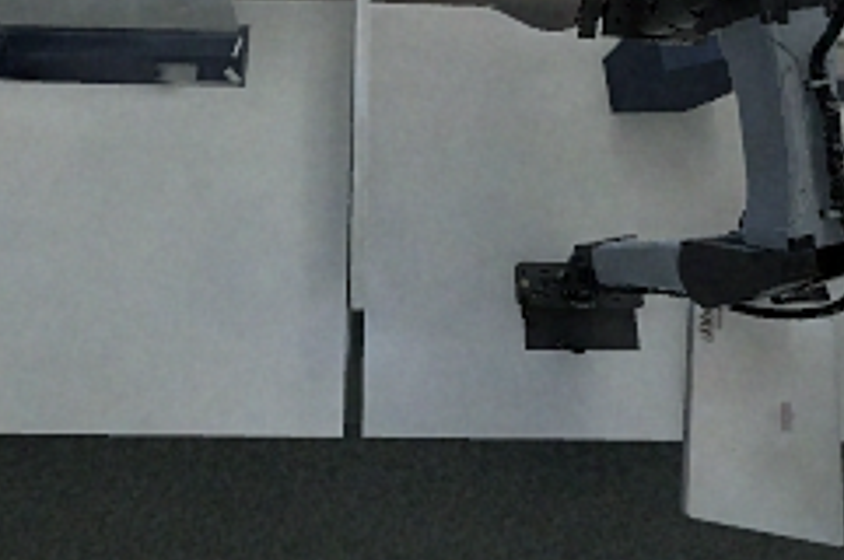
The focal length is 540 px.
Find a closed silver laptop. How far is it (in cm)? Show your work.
Location: (754, 421)
Edge pixels: (682, 420), (840, 426)
Apparent size = sqrt((840 - 682)**2 + (426 - 420)**2) = 158 px
Actual size ~ 23.8 cm
Depth = focal length * actual size / apparent size = 540 * 23.8 / 158 = 81.3 cm
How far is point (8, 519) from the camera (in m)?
1.420
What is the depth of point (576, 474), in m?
1.481
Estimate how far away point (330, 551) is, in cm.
141.9
